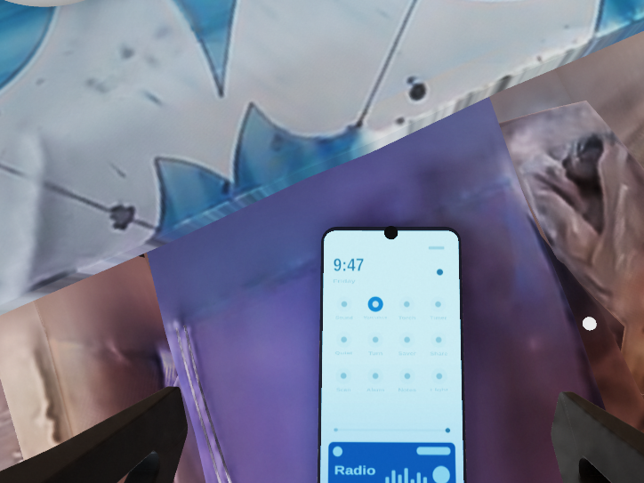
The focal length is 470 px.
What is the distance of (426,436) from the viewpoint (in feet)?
0.711

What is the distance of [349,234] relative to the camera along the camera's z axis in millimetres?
237

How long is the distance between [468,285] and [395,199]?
5.9 cm

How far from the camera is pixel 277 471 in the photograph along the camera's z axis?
0.230m

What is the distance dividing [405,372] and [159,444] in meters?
0.143

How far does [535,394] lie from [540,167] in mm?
124

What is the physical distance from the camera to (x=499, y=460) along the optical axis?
22.2 centimetres

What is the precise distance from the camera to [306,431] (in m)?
0.233

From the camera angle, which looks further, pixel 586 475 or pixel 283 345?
pixel 283 345

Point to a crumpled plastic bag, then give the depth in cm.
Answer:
[599, 186], 24.8 cm

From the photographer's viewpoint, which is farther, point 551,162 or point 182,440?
point 551,162

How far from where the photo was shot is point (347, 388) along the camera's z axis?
0.225 metres

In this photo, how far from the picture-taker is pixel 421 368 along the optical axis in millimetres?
222

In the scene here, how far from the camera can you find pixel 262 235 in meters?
0.250

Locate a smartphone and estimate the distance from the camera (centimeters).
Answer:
(366, 331), 22.8 centimeters

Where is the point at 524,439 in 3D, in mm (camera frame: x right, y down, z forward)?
(103, 101, 224)

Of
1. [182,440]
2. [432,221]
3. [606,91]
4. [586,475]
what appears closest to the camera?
[586,475]

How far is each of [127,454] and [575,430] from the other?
0.091m

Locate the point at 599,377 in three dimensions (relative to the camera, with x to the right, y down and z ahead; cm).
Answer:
(15.9, 7.8, 24.9)
